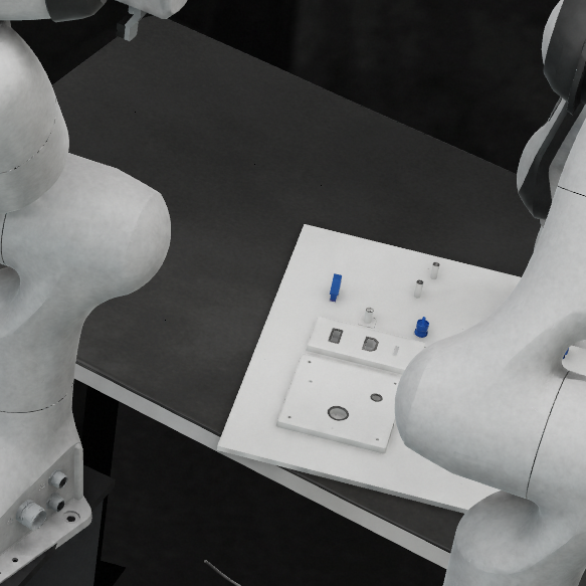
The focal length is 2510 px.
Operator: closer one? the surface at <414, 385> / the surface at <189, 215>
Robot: the surface at <414, 385>
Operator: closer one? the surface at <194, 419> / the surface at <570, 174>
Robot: the surface at <570, 174>
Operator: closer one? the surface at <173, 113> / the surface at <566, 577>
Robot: the surface at <566, 577>
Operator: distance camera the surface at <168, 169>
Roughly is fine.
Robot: 2.8 m
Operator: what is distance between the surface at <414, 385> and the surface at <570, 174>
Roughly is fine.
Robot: 0.2 m
